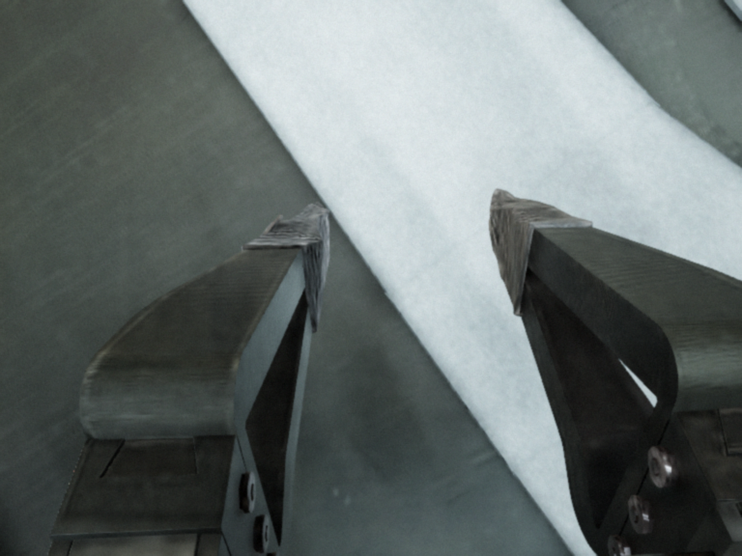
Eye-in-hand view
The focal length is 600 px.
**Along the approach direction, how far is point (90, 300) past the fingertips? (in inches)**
3.6 in

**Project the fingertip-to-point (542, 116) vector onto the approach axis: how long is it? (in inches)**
3.7 in

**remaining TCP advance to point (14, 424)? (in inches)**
2.3 in

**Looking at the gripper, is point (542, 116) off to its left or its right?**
right

